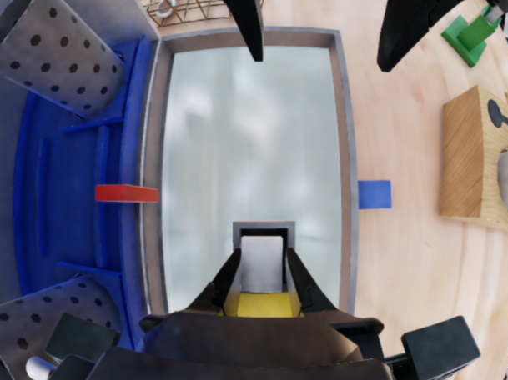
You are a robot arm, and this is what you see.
What move in the plane normal to the approach direction makes the tool tip face the green holder @ [475, 30] head-on?

right 27.1 centimetres; up 19.7 centimetres

how far left-right is the wooden block @ [470, 191] relative to the hand

right 18.6 centimetres

How much farther forward along the approach axis is the green holder @ [475, 30] than the fingertips?

15.0 centimetres

